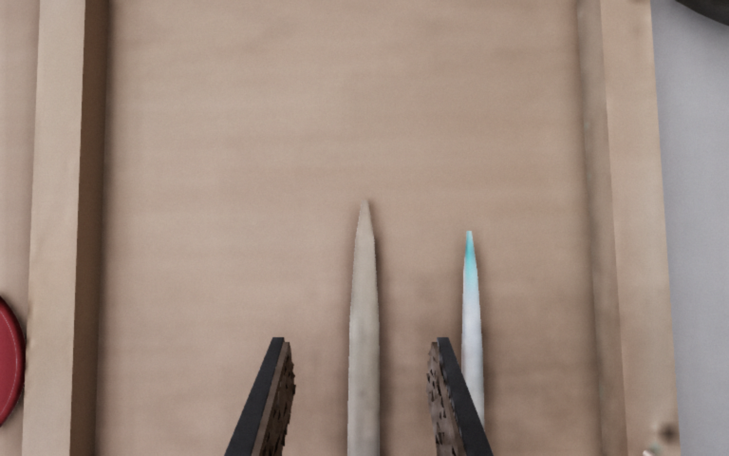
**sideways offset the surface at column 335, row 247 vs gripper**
1.3 cm left

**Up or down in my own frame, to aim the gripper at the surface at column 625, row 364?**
Down

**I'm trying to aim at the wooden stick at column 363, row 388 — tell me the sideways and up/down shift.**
0.1 cm right; 3.5 cm down

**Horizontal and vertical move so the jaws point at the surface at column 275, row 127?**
4.3 cm left; 7.1 cm up

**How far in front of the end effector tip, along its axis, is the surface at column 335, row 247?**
~5.9 cm

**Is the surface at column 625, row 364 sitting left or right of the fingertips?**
Right

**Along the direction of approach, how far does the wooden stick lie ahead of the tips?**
~2.1 cm

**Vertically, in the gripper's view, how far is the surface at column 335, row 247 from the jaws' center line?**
1.8 cm up

